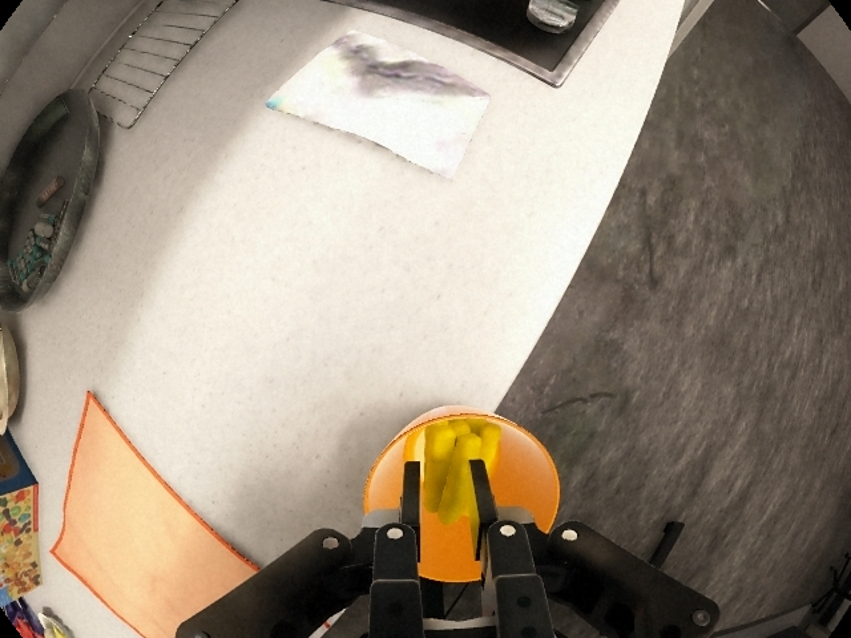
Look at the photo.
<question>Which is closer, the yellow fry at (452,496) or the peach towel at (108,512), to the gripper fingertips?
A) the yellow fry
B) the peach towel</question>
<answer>A) the yellow fry</answer>
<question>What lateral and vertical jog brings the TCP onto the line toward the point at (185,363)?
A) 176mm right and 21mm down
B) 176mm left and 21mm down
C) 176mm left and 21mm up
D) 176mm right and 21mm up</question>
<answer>C) 176mm left and 21mm up</answer>
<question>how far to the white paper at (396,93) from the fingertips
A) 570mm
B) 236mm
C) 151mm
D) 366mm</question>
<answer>B) 236mm</answer>
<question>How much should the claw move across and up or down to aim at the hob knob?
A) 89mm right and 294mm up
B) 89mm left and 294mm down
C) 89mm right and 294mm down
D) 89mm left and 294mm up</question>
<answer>A) 89mm right and 294mm up</answer>
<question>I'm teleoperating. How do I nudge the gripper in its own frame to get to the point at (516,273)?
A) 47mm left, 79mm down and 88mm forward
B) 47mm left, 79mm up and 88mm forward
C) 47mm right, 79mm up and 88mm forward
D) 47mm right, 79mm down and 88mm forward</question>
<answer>C) 47mm right, 79mm up and 88mm forward</answer>
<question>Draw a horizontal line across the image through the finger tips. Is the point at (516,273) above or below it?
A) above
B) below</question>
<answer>A) above</answer>
